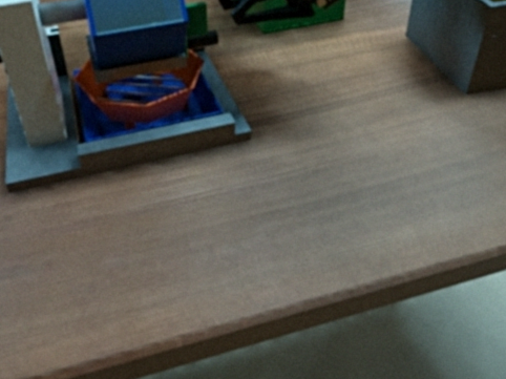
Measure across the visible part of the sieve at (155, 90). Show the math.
Actual span ≈ 12.1 cm
Endpoints: (88, 96), (192, 87)
Apparent span = √((192 − 88)² + (96 − 87)²) = 104 px
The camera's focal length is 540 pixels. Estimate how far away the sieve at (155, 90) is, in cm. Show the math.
Depth = focal length × actual span / apparent span = 540 × 12.1 / 104 = 62.8 cm
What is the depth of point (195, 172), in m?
0.557
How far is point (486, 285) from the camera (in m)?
1.297
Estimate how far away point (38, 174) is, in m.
0.540
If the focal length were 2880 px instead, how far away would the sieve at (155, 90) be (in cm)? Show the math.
Depth = focal length × actual span / apparent span = 2880 × 12.1 / 104 = 335.1 cm
